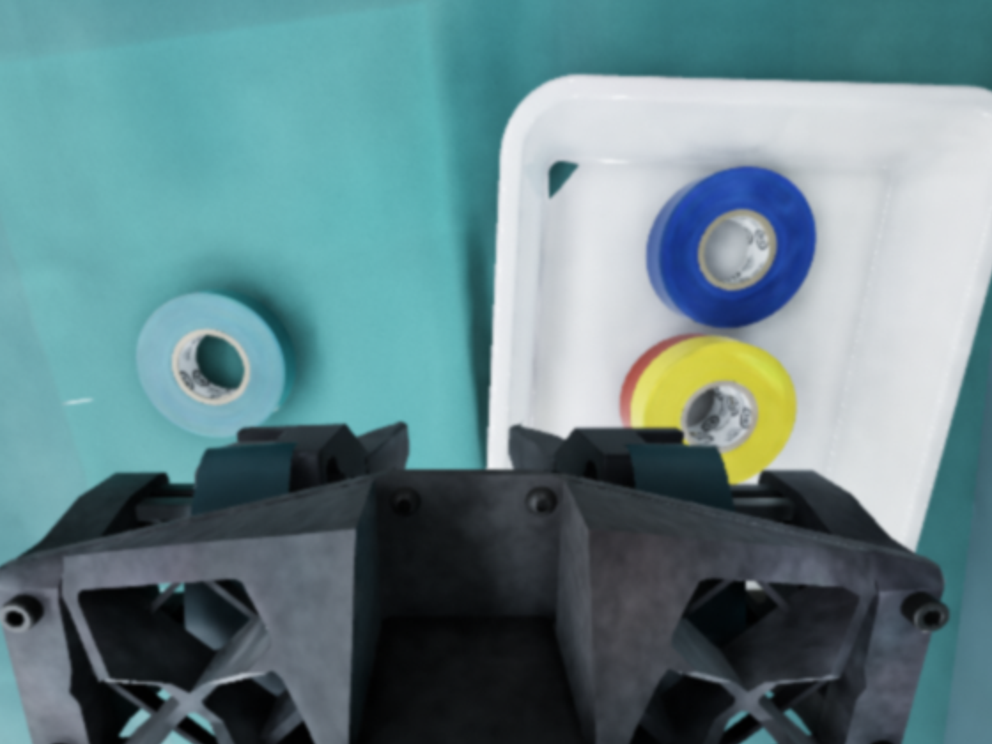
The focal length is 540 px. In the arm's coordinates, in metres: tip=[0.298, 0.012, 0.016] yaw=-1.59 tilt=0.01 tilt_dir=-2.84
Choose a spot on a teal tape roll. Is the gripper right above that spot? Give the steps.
Teal tape roll: at (165, 332)
Spot straight below the gripper: (456, 378)
Error right in the image ~ -0.141 m
Error up in the image ~ 0.027 m
Image right, in the arm's axes = (cos(yaw), sin(yaw)) = (cos(-1.59), sin(-1.59)) = (-0.019, -1.000)
Image up, in the arm's axes = (-sin(yaw), cos(yaw)) = (1.000, -0.019)
Move = error right * image right + error up * image up = -0.141 * (-0.019, -1.000) + 0.027 * (1.000, -0.019) = (0.030, 0.140) m
New position = tip + move = (0.298, 0.012) + (0.030, 0.140) = (0.328, 0.152) m
Length of the move = sqrt(0.030**2 + 0.140**2) = 0.143 m
Lined up (within 0.02 m)? 0.143 >= 0.02, so no
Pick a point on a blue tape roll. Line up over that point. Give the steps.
Blue tape roll: at (769, 277)
Spot straight below the gripper: (456, 378)
Error right in the image ~ 0.153 m
Error up in the image ~ 0.053 m
Image right, in the arm's axes = (cos(yaw), sin(yaw)) = (cos(-1.59), sin(-1.59)) = (-0.019, -1.000)
Image up, in the arm's axes = (-sin(yaw), cos(yaw)) = (1.000, -0.019)
Move = error right * image right + error up * image up = 0.153 * (-0.019, -1.000) + 0.053 * (1.000, -0.019) = (0.050, -0.154) m
New position = tip + move = (0.298, 0.012) + (0.050, -0.154) = (0.348, -0.142) m
Length of the move = sqrt(0.050**2 + (-0.154)**2) = 0.162 m
Lined up to begin with (within 0.02 m)? 0.162 >= 0.02, so no
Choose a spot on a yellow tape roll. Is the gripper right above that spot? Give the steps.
Yellow tape roll: at (656, 392)
Spot straight below the gripper: (456, 378)
Error right in the image ~ 0.095 m
Error up in the image ~ 0.000 m
Image right, in the arm's axes = (cos(yaw), sin(yaw)) = (cos(-1.59), sin(-1.59)) = (-0.019, -1.000)
Image up, in the arm's axes = (-sin(yaw), cos(yaw)) = (1.000, -0.019)
Move = error right * image right + error up * image up = 0.095 * (-0.019, -1.000) + 0.000 * (1.000, -0.019) = (-0.002, -0.095) m
New position = tip + move = (0.298, 0.012) + (-0.002, -0.095) = (0.296, -0.083) m
Length of the move = sqrt((-0.002)**2 + (-0.095)**2) = 0.095 m
Lined up (within 0.02 m)? 0.095 >= 0.02, so no
